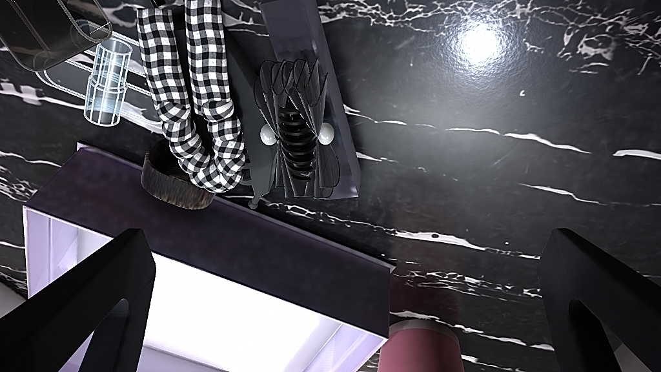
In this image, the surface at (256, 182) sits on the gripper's left.
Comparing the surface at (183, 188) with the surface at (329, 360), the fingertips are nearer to the surface at (183, 188).
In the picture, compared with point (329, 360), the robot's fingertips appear higher.
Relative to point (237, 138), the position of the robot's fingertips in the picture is lower.
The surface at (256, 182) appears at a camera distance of 27.5 centimetres.
